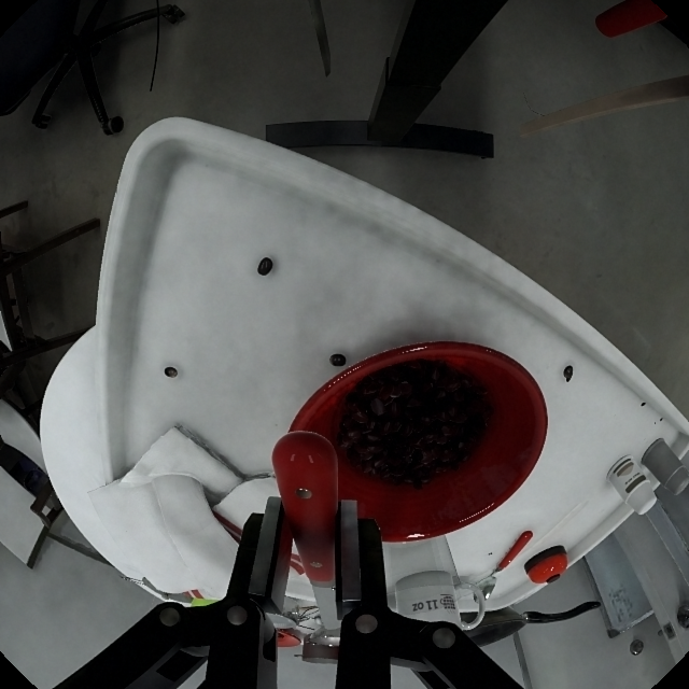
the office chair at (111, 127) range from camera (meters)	0.64
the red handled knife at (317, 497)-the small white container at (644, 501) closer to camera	red handled knife
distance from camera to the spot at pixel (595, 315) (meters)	0.94
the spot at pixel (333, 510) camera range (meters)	0.09
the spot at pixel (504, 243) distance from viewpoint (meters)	0.85
